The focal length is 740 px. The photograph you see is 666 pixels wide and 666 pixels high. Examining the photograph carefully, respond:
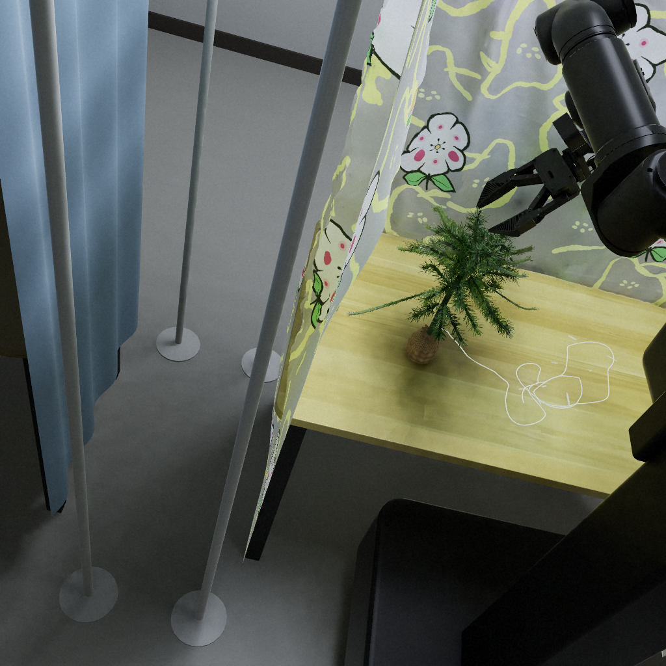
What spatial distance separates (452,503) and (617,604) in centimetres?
118.4

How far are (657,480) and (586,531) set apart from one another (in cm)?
20.6

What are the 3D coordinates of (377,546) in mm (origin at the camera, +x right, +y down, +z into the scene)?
(106, 507, 1763)

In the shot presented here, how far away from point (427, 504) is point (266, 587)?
0.49m

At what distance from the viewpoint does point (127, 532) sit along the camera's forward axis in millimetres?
1976

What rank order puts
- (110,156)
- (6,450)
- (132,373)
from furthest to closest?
(132,373) > (6,450) > (110,156)

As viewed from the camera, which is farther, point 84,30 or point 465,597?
point 465,597

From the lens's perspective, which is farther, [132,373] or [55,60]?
[132,373]

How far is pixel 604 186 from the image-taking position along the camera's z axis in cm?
99.4

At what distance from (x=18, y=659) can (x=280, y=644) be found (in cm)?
61.9

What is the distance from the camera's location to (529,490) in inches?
92.30

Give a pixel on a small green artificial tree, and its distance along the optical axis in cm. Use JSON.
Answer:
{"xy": [419, 344], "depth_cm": 155.7}

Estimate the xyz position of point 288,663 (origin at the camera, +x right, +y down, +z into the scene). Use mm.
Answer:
(-111, 825, 1858)

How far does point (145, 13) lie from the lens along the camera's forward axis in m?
1.29

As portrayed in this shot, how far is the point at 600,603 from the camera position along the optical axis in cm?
111.7

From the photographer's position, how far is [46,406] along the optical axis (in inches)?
51.56

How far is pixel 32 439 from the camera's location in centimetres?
208.4

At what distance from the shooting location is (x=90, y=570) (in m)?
1.73
